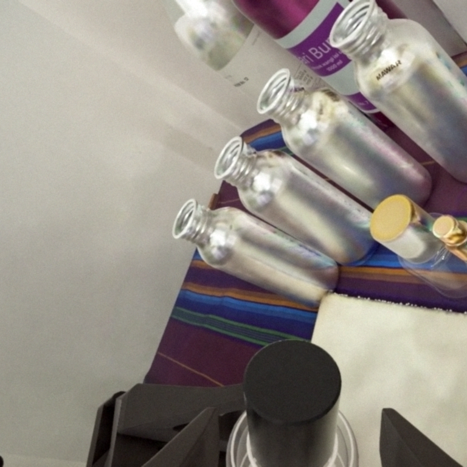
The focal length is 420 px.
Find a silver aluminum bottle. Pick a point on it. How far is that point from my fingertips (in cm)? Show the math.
Where the fingertips would meet: pixel (299, 426), depth ≈ 11.6 cm
Silver aluminum bottle: pixel (328, 219), depth ≈ 34.5 cm
Ahead = object depth − fingertip depth = 34.5 − 11.6 = 22.9 cm
Right of the fingertips ≈ 2.8 cm
Down from the fingertips ≈ -6.4 cm
Total distance = √(ahead² + right² + down²) = √(22.9² + 2.8² + (-6.4)²) = 23.9 cm
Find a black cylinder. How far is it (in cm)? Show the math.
Position in the image: (286, 394)
Opposite edges: (245, 403), (339, 403)
Apparent size = 339 − 245 = 94 px
Actual size ≈ 2.6 cm
Distance = focal length × actual size / apparent size = 420 × 2.6 / 94 = 11.6 cm
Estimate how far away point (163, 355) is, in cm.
62.5
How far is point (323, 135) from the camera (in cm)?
29.4
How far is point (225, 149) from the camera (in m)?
0.334
